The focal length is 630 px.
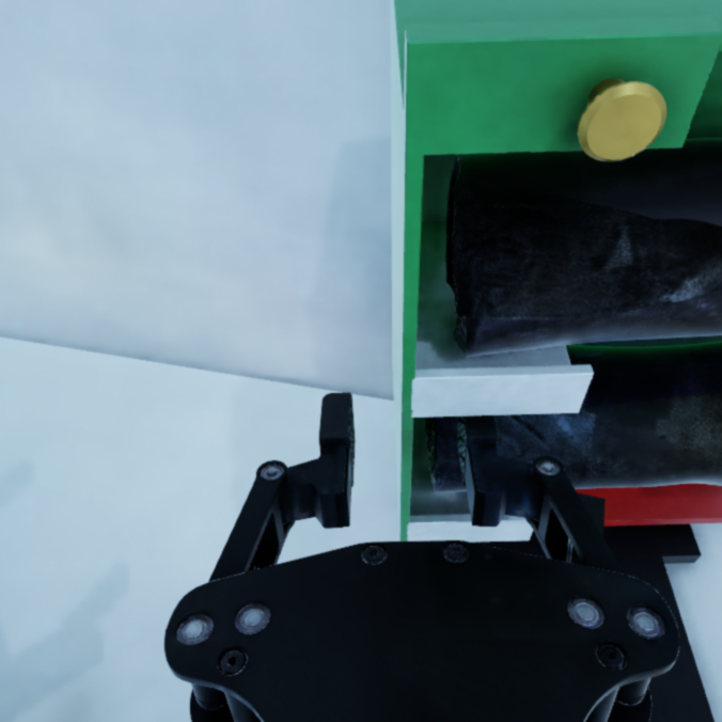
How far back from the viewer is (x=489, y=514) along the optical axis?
0.150 m

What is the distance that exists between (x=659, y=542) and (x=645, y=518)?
0.023m

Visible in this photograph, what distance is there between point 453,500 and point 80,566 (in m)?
0.224

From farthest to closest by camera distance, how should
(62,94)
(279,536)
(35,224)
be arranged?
(35,224)
(62,94)
(279,536)

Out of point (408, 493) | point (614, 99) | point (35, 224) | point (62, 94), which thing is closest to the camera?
point (614, 99)

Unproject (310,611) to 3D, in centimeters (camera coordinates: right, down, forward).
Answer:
(-0.9, 4.6, 11.6)

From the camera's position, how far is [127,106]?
0.283 metres

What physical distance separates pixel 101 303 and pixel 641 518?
0.336 meters

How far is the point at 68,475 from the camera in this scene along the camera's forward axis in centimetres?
37.5

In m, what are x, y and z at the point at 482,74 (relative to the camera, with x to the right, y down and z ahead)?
(0.017, -0.041, 0.089)

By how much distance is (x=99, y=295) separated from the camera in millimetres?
396

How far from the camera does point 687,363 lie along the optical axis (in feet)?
0.647

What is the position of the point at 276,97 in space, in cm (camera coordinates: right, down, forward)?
(-3.5, -11.0, 26.2)

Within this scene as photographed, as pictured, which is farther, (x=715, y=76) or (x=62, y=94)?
(x=62, y=94)

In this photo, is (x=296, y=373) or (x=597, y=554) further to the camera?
(x=296, y=373)

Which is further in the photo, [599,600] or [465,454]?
[465,454]

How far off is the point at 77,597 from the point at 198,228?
0.654 feet

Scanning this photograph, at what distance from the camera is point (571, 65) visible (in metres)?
0.088

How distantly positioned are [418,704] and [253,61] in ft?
0.775

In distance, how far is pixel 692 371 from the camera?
0.195 meters

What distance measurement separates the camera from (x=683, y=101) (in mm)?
92

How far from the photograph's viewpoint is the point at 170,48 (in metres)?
0.256

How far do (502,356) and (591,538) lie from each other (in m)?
0.051
